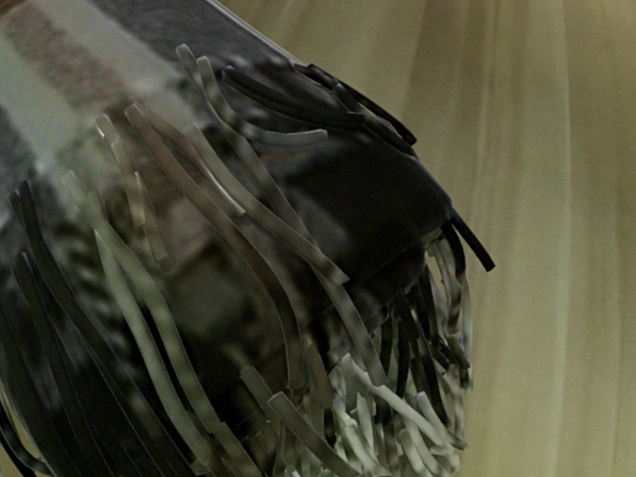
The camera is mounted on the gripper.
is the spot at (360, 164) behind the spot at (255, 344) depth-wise yes
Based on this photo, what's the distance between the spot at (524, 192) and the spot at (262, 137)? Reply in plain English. Approximately 177 mm.
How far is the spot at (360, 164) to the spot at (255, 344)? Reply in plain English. Estimated: 52 mm.
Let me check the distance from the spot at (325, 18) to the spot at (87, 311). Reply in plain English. It's about 251 mm.
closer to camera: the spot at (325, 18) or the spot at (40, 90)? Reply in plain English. The spot at (40, 90) is closer.
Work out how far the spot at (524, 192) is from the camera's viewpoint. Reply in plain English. 253 mm, roughly.
